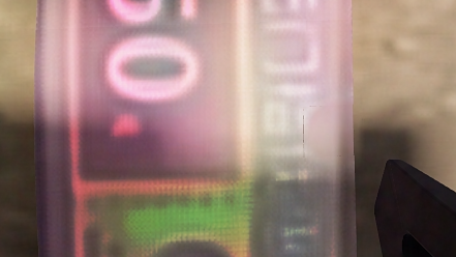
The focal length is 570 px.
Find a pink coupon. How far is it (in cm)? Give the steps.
Position in the image: (186, 2)
Edges: (34, 81), (353, 81)
Span in pixels = 353 - 34 = 319 px
True span ≈ 7.3 cm
Distance from the camera = focal length * true span / span in pixels = 570 * 7.3 / 319 = 13.0 cm
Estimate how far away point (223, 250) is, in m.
0.13
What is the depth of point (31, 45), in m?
0.13
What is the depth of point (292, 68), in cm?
13.2
